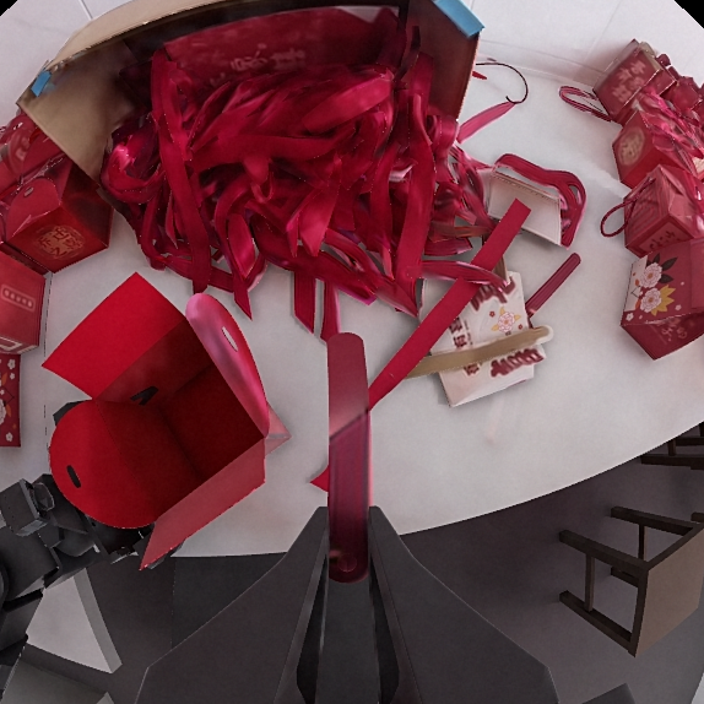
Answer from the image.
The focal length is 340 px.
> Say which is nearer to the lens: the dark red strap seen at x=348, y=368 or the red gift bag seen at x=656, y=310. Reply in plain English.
The dark red strap seen at x=348, y=368 and the red gift bag seen at x=656, y=310 differ in depth, and the closer of them is the dark red strap.
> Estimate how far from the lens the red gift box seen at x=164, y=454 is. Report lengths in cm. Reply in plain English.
The depth of the red gift box seen at x=164, y=454 is 23.3 cm.
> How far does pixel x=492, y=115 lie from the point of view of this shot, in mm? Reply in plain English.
Pixel x=492, y=115 appears at a camera distance of 361 mm.
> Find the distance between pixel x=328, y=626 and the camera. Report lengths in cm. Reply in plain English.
The camera sees pixel x=328, y=626 at a depth of 64.4 cm.
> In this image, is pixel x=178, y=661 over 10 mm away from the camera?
Yes.
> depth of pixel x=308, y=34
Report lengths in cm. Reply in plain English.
Relative to the camera, pixel x=308, y=34 sits at a depth of 20.5 cm.
